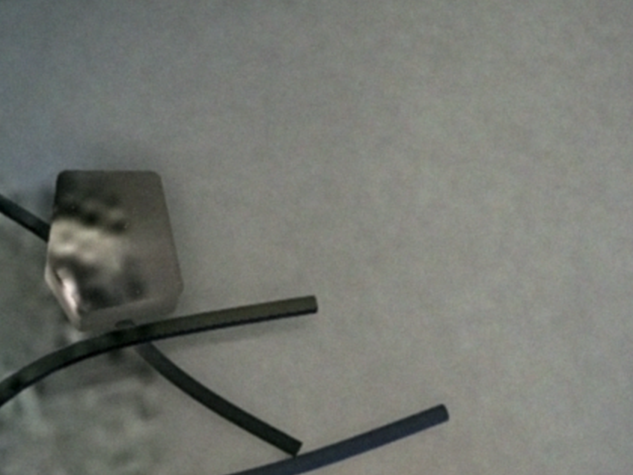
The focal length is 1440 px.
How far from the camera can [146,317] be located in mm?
558

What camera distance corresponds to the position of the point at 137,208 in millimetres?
553

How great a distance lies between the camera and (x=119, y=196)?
554 mm

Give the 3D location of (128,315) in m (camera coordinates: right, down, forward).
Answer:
(-0.072, 0.030, 0.550)

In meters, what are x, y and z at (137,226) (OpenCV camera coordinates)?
(-0.068, -0.004, 0.550)

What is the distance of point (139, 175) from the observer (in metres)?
0.559

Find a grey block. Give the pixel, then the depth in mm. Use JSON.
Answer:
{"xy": [100, 266], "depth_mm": 541}

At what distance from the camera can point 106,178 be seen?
0.556m

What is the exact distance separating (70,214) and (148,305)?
45 mm

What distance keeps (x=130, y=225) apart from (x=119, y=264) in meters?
0.017

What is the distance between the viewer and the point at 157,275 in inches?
21.42

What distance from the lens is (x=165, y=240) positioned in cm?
55.0

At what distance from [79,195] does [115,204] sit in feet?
0.046

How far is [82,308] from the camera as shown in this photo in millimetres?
534

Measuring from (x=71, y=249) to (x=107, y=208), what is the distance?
2.2cm
